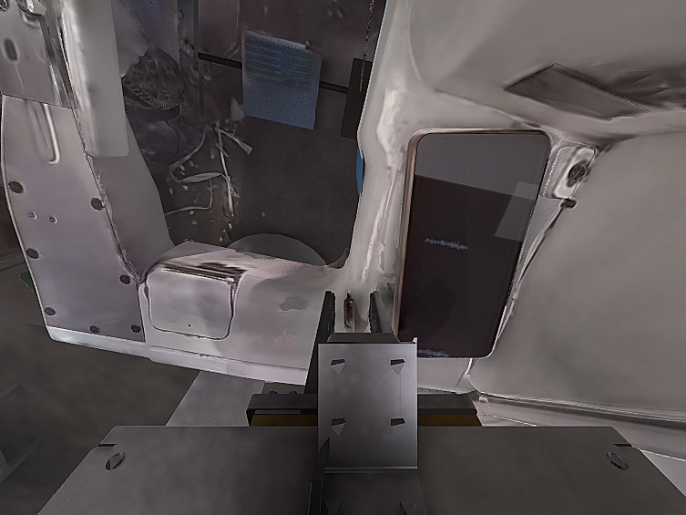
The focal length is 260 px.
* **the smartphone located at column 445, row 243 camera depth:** 6.6 inches
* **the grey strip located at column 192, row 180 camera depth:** 36.6 inches
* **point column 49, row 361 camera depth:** 49.6 inches
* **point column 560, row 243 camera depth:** 6.3 inches
